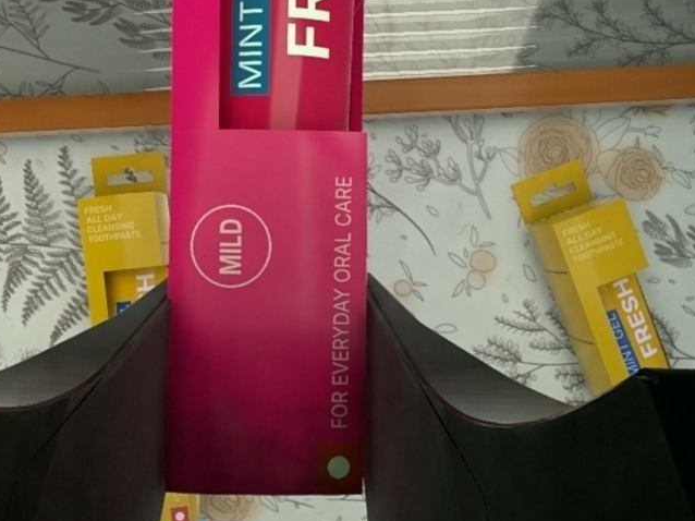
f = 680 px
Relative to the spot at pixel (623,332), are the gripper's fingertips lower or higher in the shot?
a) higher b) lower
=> a) higher
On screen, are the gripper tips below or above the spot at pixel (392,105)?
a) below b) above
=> a) below
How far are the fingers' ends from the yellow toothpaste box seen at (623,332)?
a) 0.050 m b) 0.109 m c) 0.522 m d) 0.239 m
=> d) 0.239 m
